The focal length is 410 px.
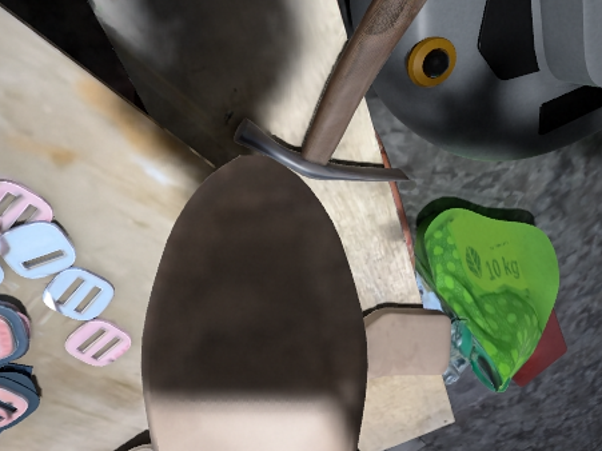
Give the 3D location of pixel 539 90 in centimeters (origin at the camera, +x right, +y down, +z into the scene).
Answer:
(36.1, -21.3, 64.8)

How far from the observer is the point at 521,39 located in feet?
1.930

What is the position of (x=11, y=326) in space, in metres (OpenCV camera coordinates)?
(-0.202, 0.068, 0.279)

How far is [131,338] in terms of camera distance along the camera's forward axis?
33.2 centimetres

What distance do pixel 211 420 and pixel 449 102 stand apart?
0.605 metres

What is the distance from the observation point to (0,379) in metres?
0.306

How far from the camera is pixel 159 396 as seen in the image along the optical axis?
0.386 ft

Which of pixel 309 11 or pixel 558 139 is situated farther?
pixel 558 139

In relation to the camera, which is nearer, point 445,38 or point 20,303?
point 20,303

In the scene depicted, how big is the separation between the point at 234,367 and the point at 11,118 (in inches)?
8.05

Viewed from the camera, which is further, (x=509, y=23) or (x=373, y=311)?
(x=509, y=23)

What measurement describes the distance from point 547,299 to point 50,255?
105.0 centimetres

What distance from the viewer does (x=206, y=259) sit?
0.372 feet

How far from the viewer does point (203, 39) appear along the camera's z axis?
0.287 metres

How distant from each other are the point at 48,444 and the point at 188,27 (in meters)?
0.378

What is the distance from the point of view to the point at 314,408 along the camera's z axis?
12.2 centimetres

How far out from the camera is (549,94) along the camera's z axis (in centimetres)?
65.7
